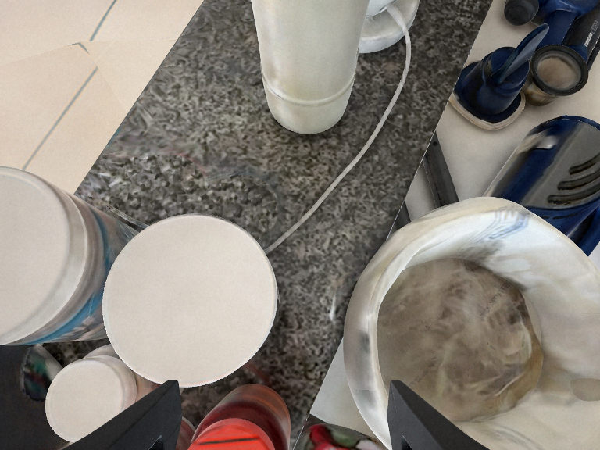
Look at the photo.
TCP lateral offset to the white cable at (401, 21) (cm; use signs: + is right): 9.0
end effector lateral offset to pixel (493, 348) (cm; count right as positive): 16.9
sideways move to pixel (251, 331) (cm; count right as positive): -2.1
pixel (537, 264) left-right relation to gripper: right
